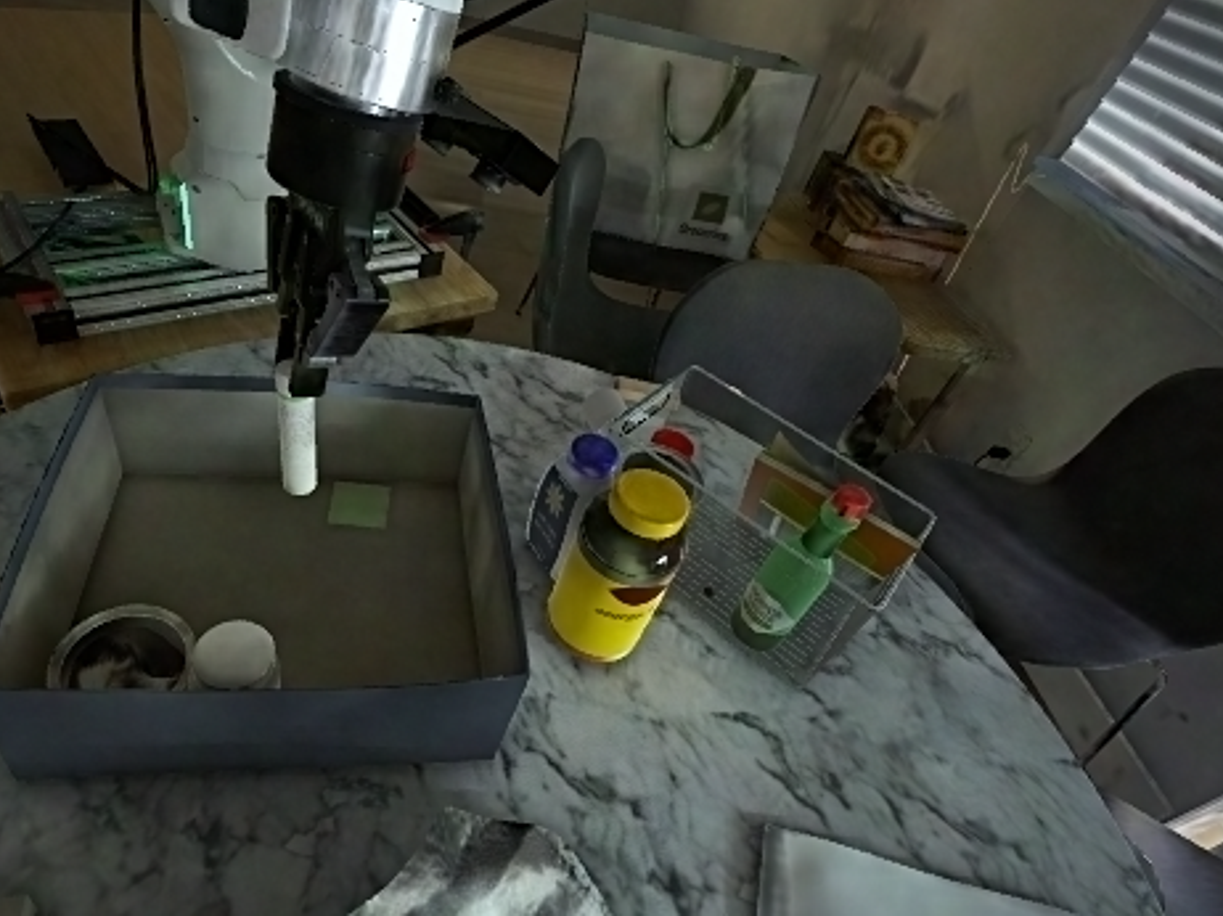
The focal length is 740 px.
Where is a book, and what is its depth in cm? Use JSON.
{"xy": [856, 255], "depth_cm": 196.5}
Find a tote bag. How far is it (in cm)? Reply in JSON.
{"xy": [713, 178], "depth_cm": 173.9}
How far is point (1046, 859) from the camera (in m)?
0.562
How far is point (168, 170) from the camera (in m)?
1.114
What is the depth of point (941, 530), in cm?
128.3
